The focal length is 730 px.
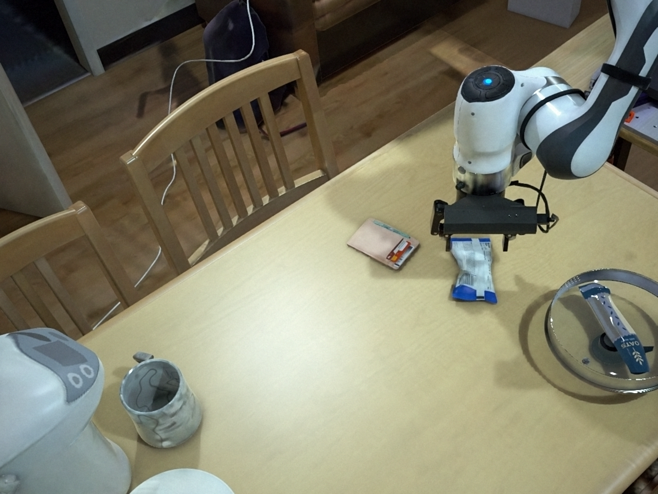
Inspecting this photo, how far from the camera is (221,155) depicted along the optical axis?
5.201 ft

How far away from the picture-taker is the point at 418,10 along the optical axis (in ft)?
9.629

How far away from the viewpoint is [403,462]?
1.057 m

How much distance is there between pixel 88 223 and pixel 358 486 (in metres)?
0.686

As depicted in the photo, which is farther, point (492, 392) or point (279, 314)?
point (279, 314)

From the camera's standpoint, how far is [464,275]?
1.238 meters

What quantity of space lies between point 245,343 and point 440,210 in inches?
15.19

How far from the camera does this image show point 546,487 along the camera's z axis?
3.330ft

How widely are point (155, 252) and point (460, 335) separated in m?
1.458

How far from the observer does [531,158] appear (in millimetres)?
1111

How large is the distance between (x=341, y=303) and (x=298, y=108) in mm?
1703

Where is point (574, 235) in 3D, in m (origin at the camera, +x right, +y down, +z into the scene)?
(0.435, -0.020, 1.300)

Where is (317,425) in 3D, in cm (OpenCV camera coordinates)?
(-1.7, 26.9, 110.9)

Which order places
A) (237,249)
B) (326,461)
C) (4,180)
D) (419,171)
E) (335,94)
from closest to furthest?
(326,461) → (237,249) → (419,171) → (4,180) → (335,94)

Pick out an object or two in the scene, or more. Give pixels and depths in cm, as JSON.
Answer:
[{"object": "chair", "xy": [224, 94], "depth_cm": 152.4}, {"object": "grey marbled mug", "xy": [165, 397], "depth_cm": 116.3}, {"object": "pink wallet", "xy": [398, 245], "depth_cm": 130.8}]

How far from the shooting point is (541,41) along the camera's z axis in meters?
2.959

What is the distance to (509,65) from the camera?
2.879m

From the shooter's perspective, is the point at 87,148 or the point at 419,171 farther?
the point at 87,148
